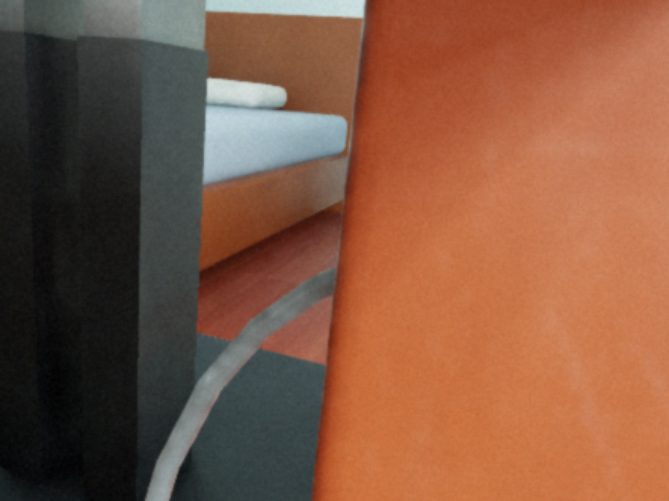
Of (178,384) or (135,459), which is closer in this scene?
(135,459)

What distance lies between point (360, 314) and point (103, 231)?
1.230 ft

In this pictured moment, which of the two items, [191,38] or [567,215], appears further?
[191,38]

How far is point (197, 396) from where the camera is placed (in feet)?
0.389

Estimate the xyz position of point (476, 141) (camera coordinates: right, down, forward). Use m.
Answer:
(0.012, -0.010, 0.054)

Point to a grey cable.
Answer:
[204, 385]

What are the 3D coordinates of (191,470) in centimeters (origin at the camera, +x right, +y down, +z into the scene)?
(-12.7, 19.4, 51.3)

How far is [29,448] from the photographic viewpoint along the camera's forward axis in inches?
18.43

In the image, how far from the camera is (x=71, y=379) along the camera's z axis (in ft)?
1.599

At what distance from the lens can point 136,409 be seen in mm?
422

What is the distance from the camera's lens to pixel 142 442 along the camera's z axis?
0.437 meters

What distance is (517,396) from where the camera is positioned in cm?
5.8

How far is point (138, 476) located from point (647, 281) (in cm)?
45.6

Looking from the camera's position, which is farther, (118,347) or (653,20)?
(118,347)

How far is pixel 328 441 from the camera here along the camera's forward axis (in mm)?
66

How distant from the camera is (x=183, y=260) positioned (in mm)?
449

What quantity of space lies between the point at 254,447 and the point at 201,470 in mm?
60
